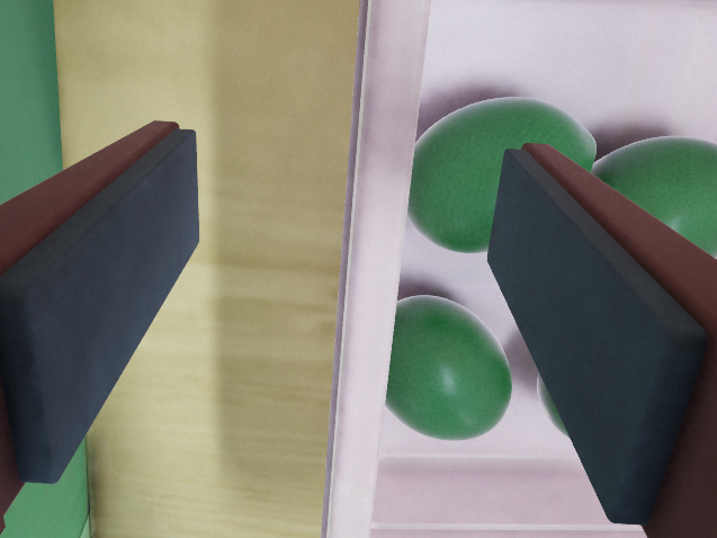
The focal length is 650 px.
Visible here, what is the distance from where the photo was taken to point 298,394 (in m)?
0.324

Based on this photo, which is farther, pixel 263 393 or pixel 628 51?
pixel 263 393

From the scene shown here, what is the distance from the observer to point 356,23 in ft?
0.836

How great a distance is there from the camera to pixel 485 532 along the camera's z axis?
0.308 m

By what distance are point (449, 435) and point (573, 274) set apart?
0.213 m

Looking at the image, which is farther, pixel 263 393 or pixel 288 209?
pixel 263 393

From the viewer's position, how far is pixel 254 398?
322mm

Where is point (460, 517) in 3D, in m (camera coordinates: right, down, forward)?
(0.048, 0.118, 0.312)

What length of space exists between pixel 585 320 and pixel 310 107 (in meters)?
0.217

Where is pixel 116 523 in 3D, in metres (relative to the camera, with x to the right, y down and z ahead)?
(-0.131, 0.138, 0.347)

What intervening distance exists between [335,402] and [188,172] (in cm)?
8.5

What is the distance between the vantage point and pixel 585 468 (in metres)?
0.064

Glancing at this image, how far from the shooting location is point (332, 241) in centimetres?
29.2

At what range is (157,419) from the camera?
32.2cm

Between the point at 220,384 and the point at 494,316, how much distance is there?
0.137 m

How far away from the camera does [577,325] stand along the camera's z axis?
0.224 feet

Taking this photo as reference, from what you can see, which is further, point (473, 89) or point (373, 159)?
point (473, 89)
